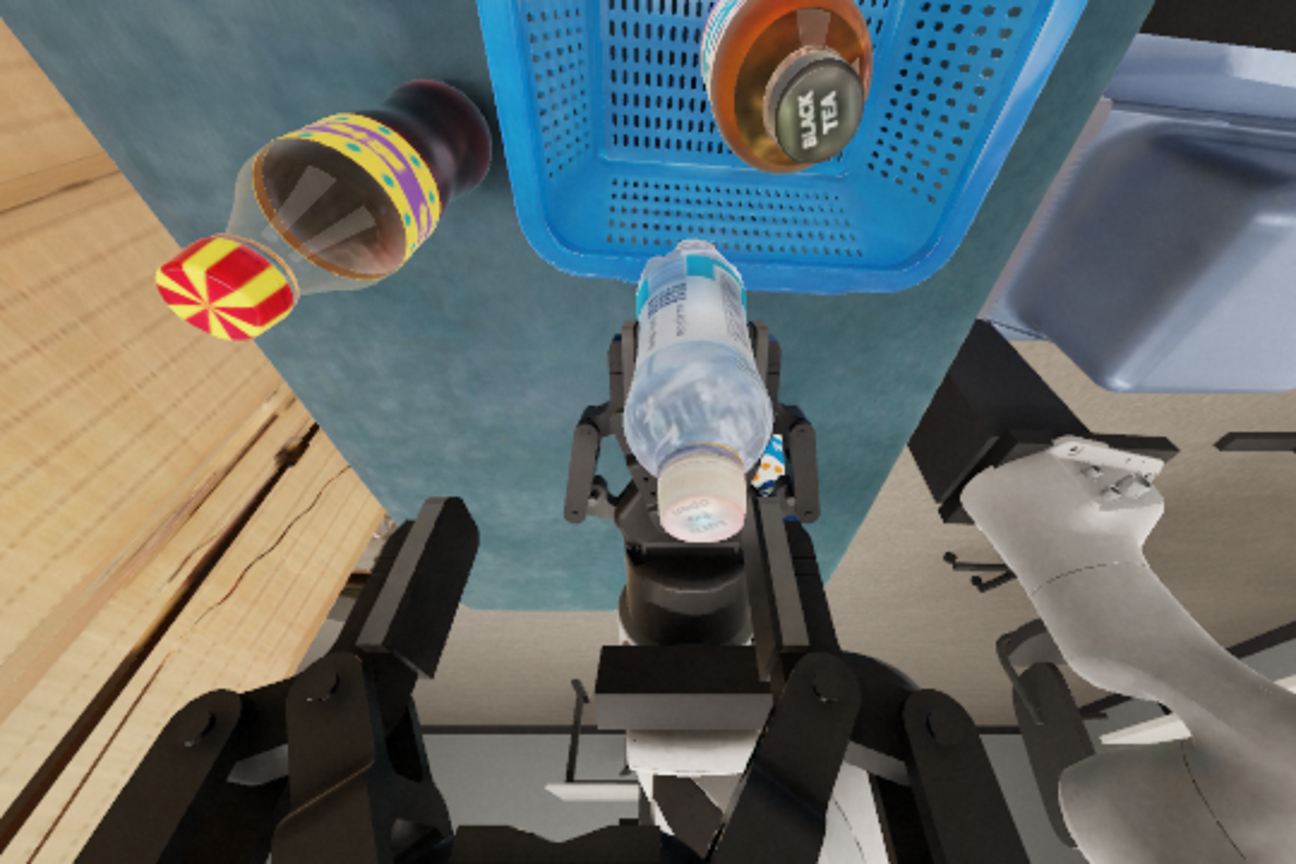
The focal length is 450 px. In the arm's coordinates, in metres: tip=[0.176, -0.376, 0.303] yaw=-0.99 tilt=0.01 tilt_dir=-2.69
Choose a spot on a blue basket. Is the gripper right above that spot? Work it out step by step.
Blue basket: pixel (577, 243)
Where the gripper would land: (649, 169)
Error right in the picture ≈ -0.042 m
Error up in the picture ≈ -0.017 m
Picture right, in the arm's axes = (cos(yaw), sin(yaw)) = (cos(-0.99), sin(-0.99)) = (0.549, -0.836)
Picture up, in the arm's axes = (-sin(yaw), cos(yaw)) = (0.836, 0.549)
Move = error right * picture right + error up * picture up = -0.042 * (0.549, -0.836) + (-0.017) * (0.836, 0.549) = (-0.037, 0.026) m
New position = tip + move = (0.176, -0.376) + (-0.037, 0.026) = (0.139, -0.350) m
Distance to move = sqrt((-0.037)^2 + 0.026^2) = 0.045 m
Lined up (within 0.02 m)? 0.045 >= 0.02, so no
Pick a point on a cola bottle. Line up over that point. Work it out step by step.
Cola bottle: pixel (315, 202)
Where the gripper would land: (649, 169)
Error right in the picture ≈ -0.123 m
Error up in the picture ≈ 0.038 m (as if seen from straight overhead; perspective puts the point's pixel below the landing spot)
Picture right, in the arm's axes = (cos(yaw), sin(yaw)) = (cos(-0.99), sin(-0.99)) = (0.549, -0.836)
Picture up, in the arm's axes = (-sin(yaw), cos(yaw)) = (0.836, 0.549)
Move = error right * picture right + error up * picture up = -0.123 * (0.549, -0.836) + 0.038 * (0.836, 0.549) = (-0.036, 0.124) m
New position = tip + move = (0.176, -0.376) + (-0.036, 0.124) = (0.140, -0.252) m
Distance to move = sqrt((-0.036)^2 + 0.124^2) = 0.129 m
Already lined up (within 0.02 m)? 0.129 >= 0.02, so no
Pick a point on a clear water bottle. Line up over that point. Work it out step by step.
Clear water bottle: pixel (718, 382)
Where the gripper would land: (649, 169)
Error right in the picture ≈ 0.034 m
Error up in the picture ≈ 0.001 m
Picture right, in the arm's axes = (cos(yaw), sin(yaw)) = (cos(-0.99), sin(-0.99)) = (0.549, -0.836)
Picture up, in the arm's axes = (-sin(yaw), cos(yaw)) = (0.836, 0.549)
Move = error right * picture right + error up * picture up = 0.034 * (0.549, -0.836) + 0.001 * (0.836, 0.549) = (0.020, -0.028) m
New position = tip + move = (0.176, -0.376) + (0.020, -0.028) = (0.196, -0.404) m
Distance to move = sqrt(0.020^2 + (-0.028)^2) = 0.034 m
Already lined up (within 0.02 m)? 0.034 >= 0.02, so no
